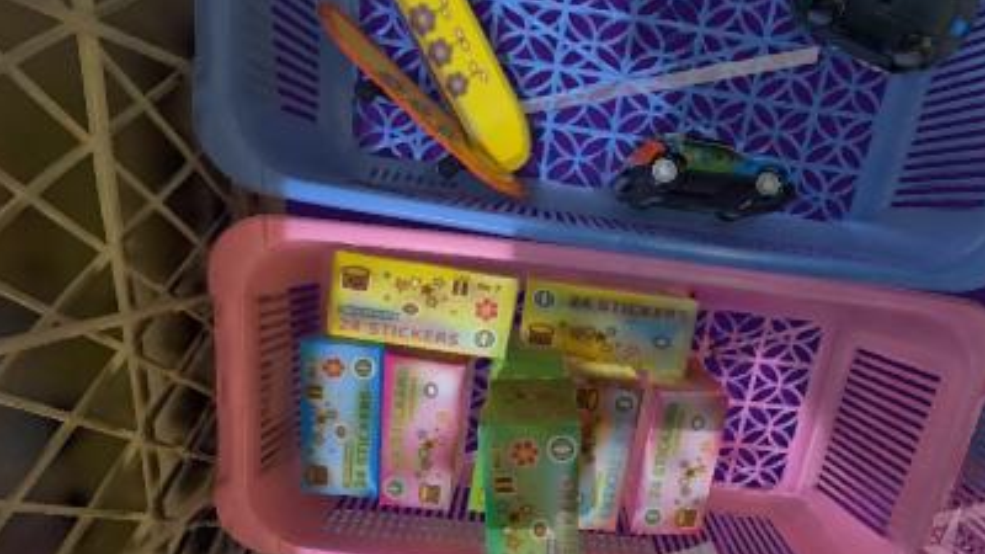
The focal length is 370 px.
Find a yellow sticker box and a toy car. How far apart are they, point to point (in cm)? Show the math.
Yellow sticker box: at (646, 323), depth ~ 14.0 cm
Toy car: at (661, 173), depth ~ 13.3 cm
Offset in the image plane ~ 5.4 cm
Depth offset = 14.0 - 13.3 = 0.7 cm
Straight-line distance = sqrt(offset in the image plane**2 + depth offset**2) = sqrt(5.4**2 + 0.7**2) = 5.4 cm
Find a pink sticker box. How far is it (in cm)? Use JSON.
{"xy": [407, 429], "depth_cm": 14.7}
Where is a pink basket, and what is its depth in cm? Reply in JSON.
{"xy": [954, 336], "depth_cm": 13.3}
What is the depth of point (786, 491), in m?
0.190
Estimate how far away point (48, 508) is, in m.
0.093
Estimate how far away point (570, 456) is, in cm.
11.4
